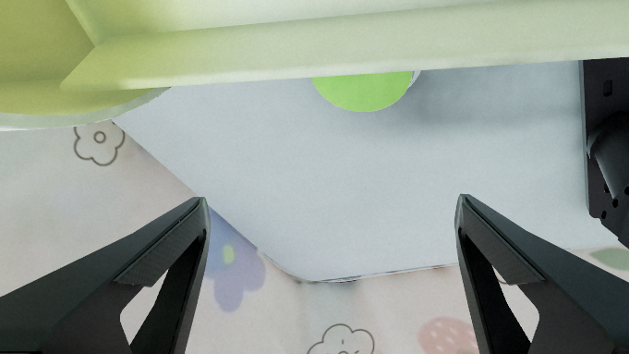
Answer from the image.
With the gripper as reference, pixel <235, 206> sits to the left.
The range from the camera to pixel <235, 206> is 466 mm.
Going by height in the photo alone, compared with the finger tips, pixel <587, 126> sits higher.
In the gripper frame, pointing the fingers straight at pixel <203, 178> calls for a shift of 139 mm left and 157 mm down.
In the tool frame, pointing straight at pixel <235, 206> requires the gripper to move down.
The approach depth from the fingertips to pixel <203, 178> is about 242 mm.
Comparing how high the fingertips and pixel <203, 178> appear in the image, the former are lower.
